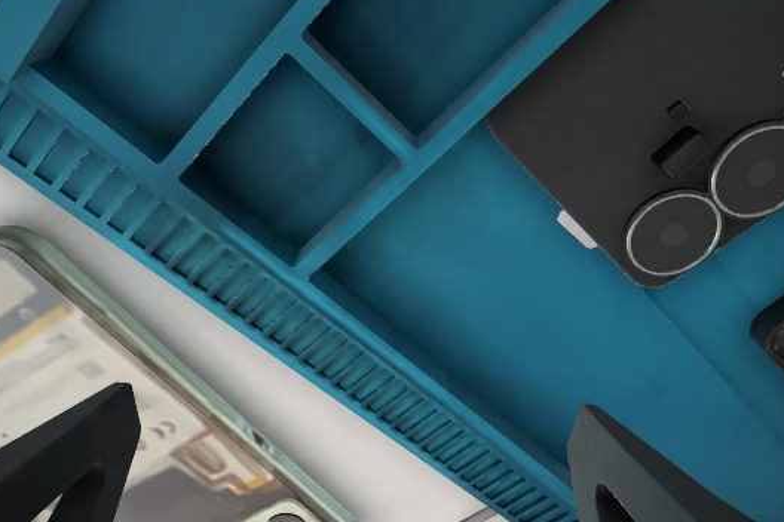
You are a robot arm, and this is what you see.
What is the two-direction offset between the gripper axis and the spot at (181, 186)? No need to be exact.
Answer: Just 0.04 meters to the left and 0.04 meters up.
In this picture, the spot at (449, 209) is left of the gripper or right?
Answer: Confirmed: right.
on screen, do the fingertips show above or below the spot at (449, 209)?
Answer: In the image, the fingertips are below the spot at (449, 209).
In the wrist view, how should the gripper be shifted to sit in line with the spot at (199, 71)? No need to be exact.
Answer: 0.04 meters to the left and 0.06 meters up, roughly.
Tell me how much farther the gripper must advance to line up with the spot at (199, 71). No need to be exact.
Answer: Around 0.05 meters forward.
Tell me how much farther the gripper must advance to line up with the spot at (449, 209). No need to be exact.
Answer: Looks like 0.05 meters.
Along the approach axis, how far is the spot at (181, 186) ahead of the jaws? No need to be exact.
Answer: 0.04 meters from the fingertips.
